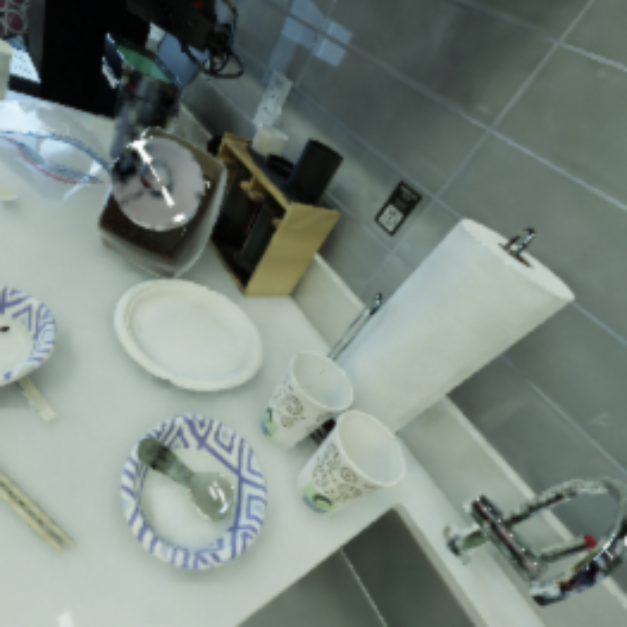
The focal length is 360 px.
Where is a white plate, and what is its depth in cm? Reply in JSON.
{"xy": [189, 346], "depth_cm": 53.6}
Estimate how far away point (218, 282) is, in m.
0.691
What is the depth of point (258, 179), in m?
0.656
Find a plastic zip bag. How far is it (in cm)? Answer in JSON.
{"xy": [25, 129], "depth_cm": 62.7}
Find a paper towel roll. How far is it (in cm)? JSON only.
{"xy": [489, 294], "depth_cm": 35.1}
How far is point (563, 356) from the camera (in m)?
0.451
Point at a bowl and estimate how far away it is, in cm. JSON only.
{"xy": [206, 444], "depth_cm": 42.3}
